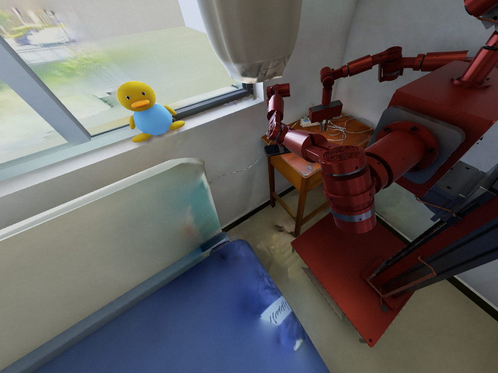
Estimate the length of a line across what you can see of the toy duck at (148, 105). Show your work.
Real size ~ 20.8 cm
Endpoints: (140, 81), (159, 134)
Size in the image = sqrt((159 - 140)**2 + (134 - 81)**2) = 56 px
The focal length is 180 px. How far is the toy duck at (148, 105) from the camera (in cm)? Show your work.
Distance = focal length * real size / size in the image = 180 * 20.8 / 56 = 66.9 cm
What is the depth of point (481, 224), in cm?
44.5
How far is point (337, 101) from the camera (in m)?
0.94
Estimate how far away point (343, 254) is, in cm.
107.3
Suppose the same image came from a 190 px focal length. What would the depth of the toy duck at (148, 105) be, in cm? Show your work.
Distance = focal length * real size / size in the image = 190 * 20.8 / 56 = 70.6 cm
